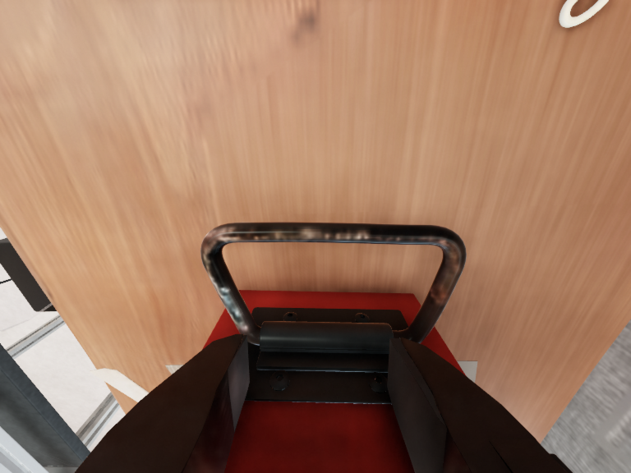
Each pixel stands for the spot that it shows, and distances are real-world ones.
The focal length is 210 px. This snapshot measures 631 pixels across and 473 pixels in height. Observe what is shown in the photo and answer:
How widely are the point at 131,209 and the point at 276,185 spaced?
8.5cm

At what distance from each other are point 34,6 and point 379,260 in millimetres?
196

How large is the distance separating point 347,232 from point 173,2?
117mm

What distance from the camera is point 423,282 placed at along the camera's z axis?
137 mm

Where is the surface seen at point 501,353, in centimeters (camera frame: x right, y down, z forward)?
(14.3, 9.0, 16.1)

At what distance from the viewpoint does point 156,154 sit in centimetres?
10.8

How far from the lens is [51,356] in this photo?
3.885 feet

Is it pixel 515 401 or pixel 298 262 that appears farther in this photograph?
pixel 515 401

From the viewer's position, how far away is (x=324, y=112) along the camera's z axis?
0.100 meters

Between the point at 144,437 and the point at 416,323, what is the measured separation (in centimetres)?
9.3

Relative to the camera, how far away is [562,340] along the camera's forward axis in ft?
0.508

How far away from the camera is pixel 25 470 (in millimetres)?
213

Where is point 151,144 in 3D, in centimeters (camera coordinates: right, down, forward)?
(-8.3, -4.7, 10.6)

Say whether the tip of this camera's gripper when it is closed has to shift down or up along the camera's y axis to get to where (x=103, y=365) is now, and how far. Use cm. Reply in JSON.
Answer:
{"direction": "down", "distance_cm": 5.8}

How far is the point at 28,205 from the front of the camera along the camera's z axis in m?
0.120

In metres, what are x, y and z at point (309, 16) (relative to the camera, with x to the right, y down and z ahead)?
(-0.003, -0.091, 0.087)

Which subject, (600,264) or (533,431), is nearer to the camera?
(600,264)

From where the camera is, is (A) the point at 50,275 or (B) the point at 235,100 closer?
(B) the point at 235,100

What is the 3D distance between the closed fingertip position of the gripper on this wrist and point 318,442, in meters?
0.019

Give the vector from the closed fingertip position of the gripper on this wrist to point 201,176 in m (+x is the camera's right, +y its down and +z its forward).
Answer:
(-0.063, -0.081, 0.037)

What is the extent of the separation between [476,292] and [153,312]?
223 millimetres

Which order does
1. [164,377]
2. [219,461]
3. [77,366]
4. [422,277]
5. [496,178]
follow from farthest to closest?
[77,366], [164,377], [422,277], [496,178], [219,461]

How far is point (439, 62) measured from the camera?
92mm

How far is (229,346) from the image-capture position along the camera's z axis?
6.9 cm

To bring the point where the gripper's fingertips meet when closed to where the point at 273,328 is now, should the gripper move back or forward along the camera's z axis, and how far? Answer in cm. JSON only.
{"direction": "forward", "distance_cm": 2.0}

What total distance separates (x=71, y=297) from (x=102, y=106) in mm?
132

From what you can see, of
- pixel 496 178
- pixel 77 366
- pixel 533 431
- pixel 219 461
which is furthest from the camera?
pixel 77 366
